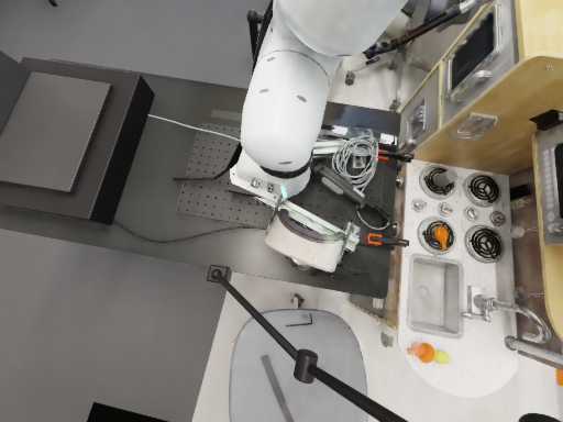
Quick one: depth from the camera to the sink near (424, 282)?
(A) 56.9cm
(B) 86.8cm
B

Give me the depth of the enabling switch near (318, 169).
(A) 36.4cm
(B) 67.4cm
B

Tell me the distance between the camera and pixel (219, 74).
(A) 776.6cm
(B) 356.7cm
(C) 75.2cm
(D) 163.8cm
D

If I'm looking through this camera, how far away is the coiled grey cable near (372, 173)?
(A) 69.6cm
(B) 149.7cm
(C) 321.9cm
A

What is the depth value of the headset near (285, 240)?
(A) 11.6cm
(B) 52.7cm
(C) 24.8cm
B

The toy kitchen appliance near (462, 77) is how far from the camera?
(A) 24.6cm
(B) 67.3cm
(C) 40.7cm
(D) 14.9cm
B

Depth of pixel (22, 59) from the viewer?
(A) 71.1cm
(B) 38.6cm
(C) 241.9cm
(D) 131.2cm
A

